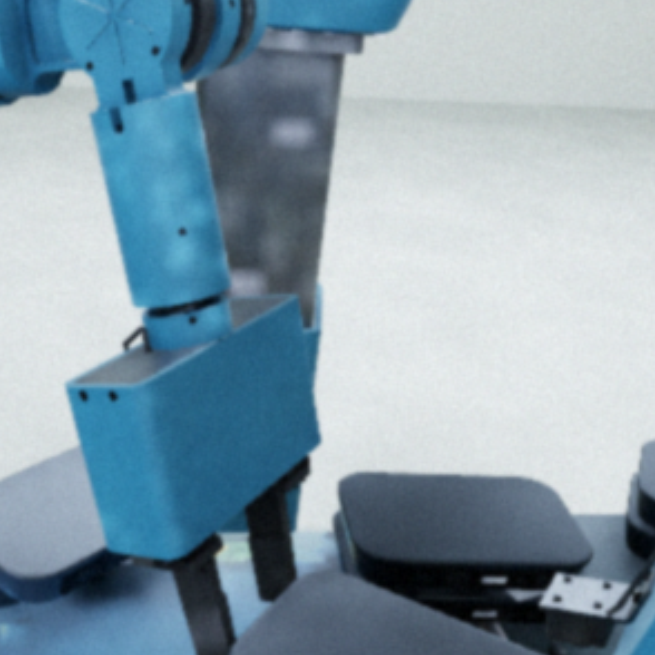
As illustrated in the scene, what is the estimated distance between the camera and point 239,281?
912mm

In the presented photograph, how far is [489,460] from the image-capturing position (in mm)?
2443

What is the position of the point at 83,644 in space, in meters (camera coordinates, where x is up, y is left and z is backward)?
(-0.203, 0.156, -0.582)

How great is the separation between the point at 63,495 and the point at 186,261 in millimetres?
277

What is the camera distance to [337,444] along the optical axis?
242.5 cm

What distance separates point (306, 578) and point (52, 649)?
184mm

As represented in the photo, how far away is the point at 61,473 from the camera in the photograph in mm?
660

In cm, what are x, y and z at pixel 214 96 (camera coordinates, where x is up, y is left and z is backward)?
(19.4, 9.9, -84.9)

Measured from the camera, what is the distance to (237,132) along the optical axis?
0.860 metres

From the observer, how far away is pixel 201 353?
42.9cm

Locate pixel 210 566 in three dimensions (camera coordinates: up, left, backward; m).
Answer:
(-0.116, 0.056, -0.450)

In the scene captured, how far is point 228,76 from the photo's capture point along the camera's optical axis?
2.765 feet

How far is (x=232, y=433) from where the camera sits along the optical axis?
449 millimetres

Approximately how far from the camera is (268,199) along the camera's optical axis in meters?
0.883
